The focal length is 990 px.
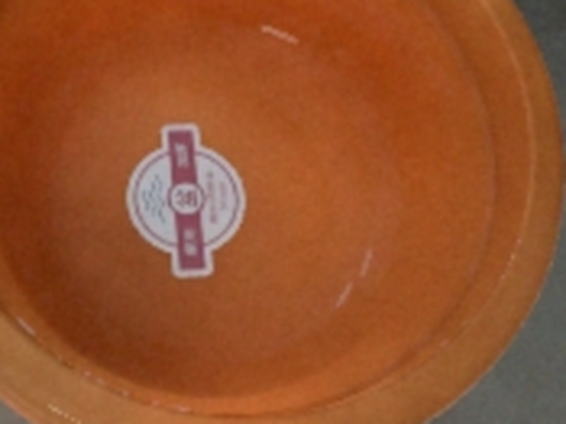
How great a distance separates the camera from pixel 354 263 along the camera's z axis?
53.8 cm

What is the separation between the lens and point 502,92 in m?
0.474

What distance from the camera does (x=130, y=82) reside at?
550mm

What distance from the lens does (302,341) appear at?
1.692ft

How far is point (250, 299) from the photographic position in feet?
1.715

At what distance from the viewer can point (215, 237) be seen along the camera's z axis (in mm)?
529

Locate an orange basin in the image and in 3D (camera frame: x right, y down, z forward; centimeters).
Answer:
(221, 101), at (-3.6, -6.3, 55.7)

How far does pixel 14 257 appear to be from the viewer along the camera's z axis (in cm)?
48.7
